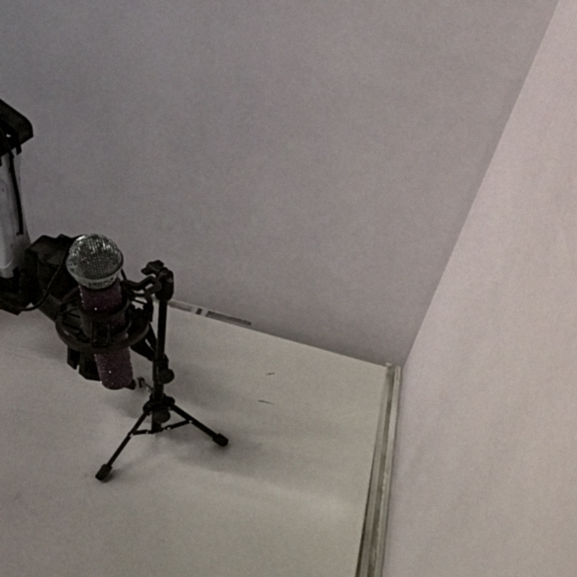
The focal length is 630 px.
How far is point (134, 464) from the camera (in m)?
0.87
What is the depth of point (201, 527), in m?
0.83
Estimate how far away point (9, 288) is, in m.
0.86
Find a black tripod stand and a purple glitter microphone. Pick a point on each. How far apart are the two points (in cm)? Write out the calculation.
Black tripod stand: at (158, 398), depth ~ 86.0 cm
Purple glitter microphone: at (101, 264), depth ~ 60.1 cm
Difference in the image plane ~ 17.6 cm
Depth difference = 86.0 - 60.1 = 25.9 cm
Straight-line distance = sqrt(difference in the image plane**2 + depth difference**2) = sqrt(17.6**2 + 25.9**2) = 31.3 cm
